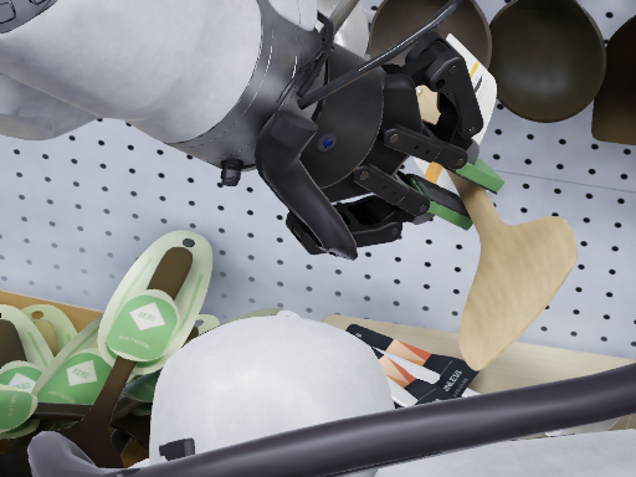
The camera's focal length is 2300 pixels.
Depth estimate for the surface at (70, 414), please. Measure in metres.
About 1.806 m
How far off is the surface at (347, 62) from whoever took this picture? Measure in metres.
About 1.145 m
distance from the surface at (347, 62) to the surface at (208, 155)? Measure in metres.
About 0.089 m
